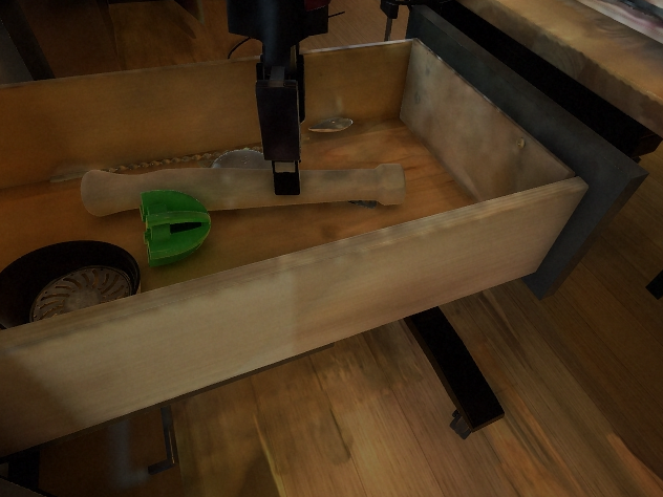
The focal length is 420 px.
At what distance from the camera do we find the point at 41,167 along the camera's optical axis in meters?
0.409

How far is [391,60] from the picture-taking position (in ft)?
1.505

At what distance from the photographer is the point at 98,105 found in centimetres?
38.6

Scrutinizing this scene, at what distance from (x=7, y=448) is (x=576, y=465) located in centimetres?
93.5

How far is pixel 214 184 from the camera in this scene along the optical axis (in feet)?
1.210

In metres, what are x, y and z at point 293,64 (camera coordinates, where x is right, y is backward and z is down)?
(-0.027, -0.303, -0.133)

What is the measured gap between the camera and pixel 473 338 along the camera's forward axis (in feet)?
3.262

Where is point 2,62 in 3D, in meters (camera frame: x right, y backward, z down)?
(-0.305, -0.405, -0.173)

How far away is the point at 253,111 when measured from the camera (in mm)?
445

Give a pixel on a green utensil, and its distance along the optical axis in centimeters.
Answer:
(170, 215), 31.9 centimeters

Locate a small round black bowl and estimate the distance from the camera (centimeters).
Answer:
(44, 269), 33.0 centimeters

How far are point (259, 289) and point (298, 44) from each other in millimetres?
240

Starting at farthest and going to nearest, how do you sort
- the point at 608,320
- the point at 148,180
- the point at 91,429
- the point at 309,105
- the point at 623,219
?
the point at 623,219 → the point at 608,320 → the point at 309,105 → the point at 148,180 → the point at 91,429

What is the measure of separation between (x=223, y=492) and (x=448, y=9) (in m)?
0.854

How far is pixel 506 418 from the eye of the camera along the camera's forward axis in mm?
870

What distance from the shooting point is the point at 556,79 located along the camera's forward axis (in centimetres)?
38.2

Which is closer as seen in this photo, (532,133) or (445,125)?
(532,133)

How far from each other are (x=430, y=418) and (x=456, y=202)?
0.610 metres

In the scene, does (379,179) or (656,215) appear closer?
(379,179)
